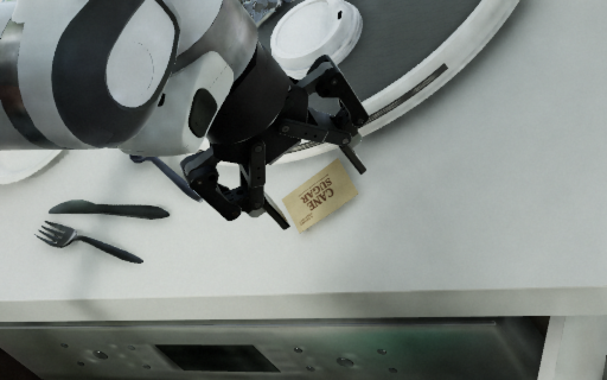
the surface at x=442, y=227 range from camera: 1009 mm
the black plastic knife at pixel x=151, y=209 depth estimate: 1195 mm
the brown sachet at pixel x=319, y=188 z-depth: 1095 mm
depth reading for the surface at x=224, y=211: 991 mm
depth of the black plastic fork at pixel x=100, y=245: 1196 mm
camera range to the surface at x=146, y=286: 1144 mm
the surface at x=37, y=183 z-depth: 1322 mm
